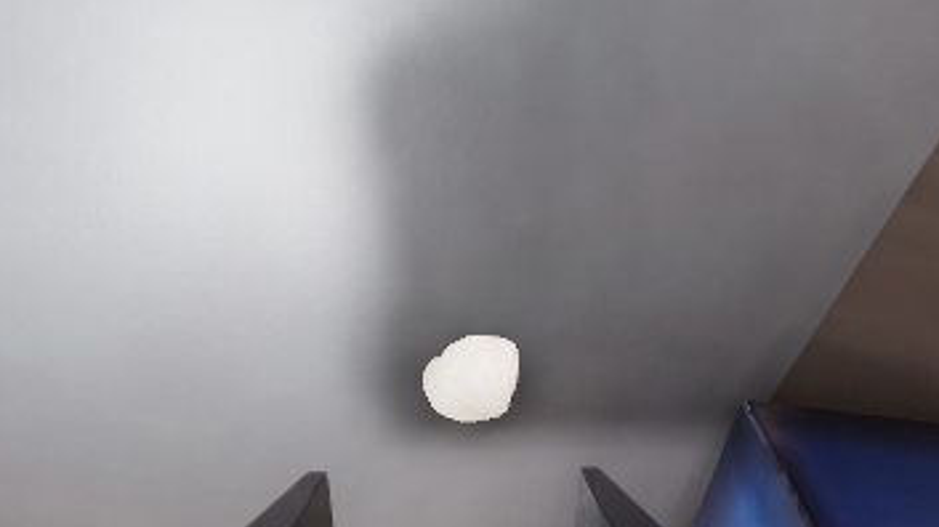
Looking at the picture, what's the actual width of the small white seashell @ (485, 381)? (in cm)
1.7cm

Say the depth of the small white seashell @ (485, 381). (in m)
0.141m

